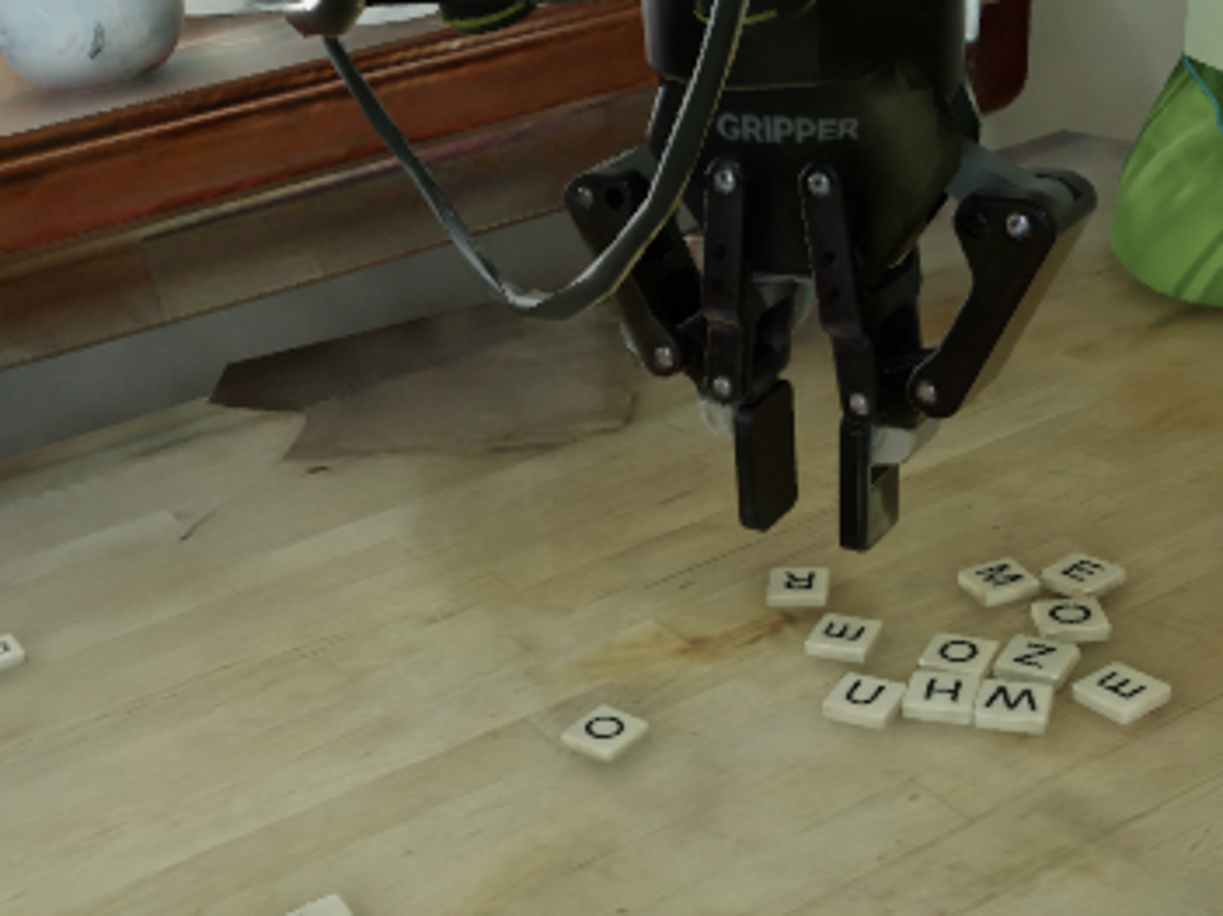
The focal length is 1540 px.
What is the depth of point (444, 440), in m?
0.65
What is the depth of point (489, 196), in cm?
65.1
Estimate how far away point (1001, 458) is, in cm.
56.4
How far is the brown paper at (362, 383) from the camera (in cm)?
74.4
